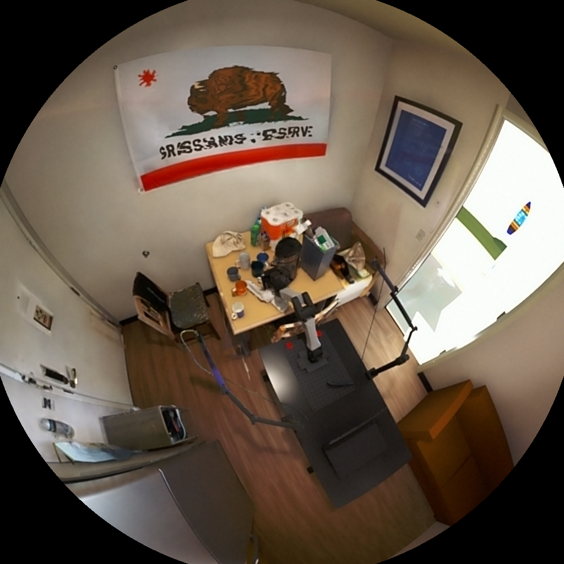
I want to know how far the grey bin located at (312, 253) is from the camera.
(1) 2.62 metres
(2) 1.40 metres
(2) 1.40 metres
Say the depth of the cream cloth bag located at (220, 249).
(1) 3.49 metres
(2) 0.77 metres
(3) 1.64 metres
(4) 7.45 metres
(3) 1.64 metres
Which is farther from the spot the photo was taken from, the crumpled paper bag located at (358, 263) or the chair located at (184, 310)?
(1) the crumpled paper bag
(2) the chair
(1) the crumpled paper bag
